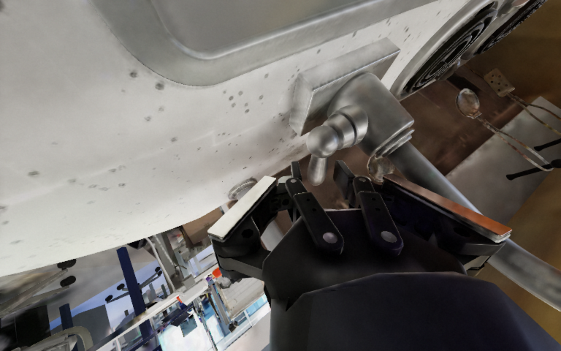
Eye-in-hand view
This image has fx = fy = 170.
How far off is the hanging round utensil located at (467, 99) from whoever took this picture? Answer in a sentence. The hanging round utensil located at (467, 99) appears at a camera distance of 26.2cm.
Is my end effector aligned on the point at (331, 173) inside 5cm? nope
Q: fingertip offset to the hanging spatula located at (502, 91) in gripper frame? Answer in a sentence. The gripper-frame move from the fingertips to the hanging spatula located at (502, 91) is 33.0cm right, 6.4cm up and 16.2cm forward.
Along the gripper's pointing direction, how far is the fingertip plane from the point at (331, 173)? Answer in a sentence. The remaining forward travel before the fingers are even with the point at (331, 173) is 8.3cm.
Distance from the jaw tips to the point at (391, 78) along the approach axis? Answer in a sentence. The forward offset of the point at (391, 78) from the gripper's fingertips along the gripper's axis is 9.6cm.
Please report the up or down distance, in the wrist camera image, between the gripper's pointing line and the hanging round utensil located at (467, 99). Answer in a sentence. Relative to where the jaws point in the wrist view, the hanging round utensil located at (467, 99) is 5.4cm up.
